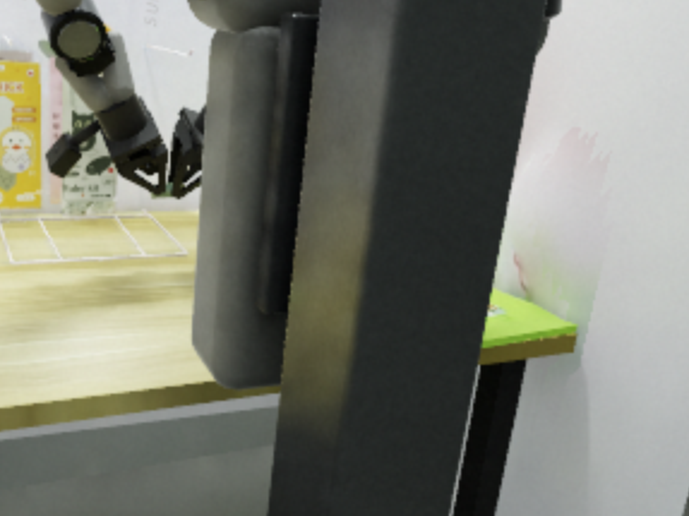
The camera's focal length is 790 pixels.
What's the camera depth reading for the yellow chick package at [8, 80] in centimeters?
Estimated at 103.6 centimetres.
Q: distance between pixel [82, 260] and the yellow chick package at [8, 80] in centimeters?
I get 26.7 centimetres.
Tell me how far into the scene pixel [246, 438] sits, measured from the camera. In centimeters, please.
Roughly 202.0 centimetres.
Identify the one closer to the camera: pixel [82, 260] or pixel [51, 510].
I'd say pixel [82, 260].
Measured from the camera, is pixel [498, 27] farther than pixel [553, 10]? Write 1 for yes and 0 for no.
0
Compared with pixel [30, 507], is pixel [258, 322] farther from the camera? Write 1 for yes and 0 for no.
0
